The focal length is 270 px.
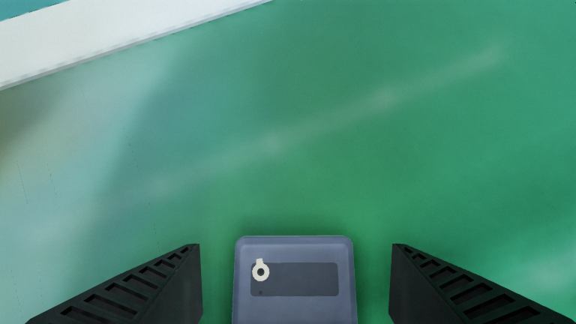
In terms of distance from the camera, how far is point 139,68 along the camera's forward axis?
0.465ft

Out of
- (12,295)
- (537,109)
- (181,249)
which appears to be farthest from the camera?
(537,109)

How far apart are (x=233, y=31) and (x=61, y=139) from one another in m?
0.101

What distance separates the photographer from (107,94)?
0.138 meters

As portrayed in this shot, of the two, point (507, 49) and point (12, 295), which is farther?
point (507, 49)

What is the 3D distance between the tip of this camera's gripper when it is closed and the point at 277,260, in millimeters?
8

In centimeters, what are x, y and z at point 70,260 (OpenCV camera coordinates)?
(-9.3, 4.2, 11.7)

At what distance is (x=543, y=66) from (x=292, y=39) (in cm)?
13.2

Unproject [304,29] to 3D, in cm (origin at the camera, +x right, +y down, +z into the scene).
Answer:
(0.9, -7.2, 14.8)

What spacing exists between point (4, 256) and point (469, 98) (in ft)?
0.740

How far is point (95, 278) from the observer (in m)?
0.116

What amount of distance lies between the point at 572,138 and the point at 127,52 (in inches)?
8.93

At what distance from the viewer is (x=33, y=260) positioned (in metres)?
0.117

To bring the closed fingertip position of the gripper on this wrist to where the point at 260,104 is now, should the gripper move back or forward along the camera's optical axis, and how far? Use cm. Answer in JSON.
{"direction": "forward", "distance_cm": 3.1}

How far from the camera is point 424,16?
5.94 inches

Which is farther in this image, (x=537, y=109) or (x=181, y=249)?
(x=537, y=109)

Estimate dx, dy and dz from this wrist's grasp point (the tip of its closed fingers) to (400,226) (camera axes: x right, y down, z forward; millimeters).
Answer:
(47, -13, 16)

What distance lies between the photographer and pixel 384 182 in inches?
4.99

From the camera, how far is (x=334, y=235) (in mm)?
121

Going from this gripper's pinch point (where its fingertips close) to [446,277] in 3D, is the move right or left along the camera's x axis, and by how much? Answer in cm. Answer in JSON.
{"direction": "right", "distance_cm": 4.1}

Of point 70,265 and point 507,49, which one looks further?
point 507,49

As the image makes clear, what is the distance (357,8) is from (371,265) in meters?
0.134

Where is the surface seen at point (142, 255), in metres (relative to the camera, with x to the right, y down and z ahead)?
(-0.062, 0.040, 0.118)

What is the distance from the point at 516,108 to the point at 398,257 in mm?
107

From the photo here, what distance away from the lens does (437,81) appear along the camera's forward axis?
14.1 cm

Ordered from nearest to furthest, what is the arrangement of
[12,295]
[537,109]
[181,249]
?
1. [181,249]
2. [12,295]
3. [537,109]

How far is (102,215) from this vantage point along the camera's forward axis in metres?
0.122
